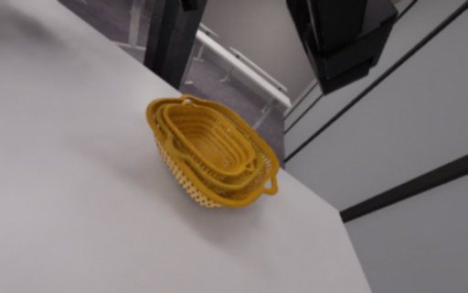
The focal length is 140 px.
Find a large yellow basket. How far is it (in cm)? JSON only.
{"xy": [235, 203], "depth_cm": 14.0}
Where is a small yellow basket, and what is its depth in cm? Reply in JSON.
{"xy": [179, 134], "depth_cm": 15.6}
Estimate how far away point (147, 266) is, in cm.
13.1
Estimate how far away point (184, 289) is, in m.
0.134
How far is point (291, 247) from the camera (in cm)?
23.4
